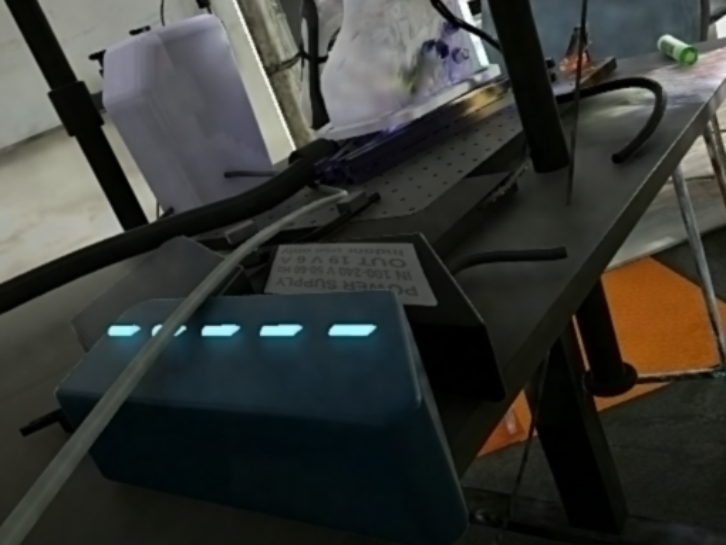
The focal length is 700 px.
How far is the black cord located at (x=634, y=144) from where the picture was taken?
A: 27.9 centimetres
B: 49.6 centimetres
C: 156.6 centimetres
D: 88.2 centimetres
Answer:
B: 49.6 centimetres
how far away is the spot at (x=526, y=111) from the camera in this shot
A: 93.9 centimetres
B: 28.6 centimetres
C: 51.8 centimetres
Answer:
C: 51.8 centimetres
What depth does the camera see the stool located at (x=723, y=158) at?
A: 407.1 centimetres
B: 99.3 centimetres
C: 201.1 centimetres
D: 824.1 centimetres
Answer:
C: 201.1 centimetres
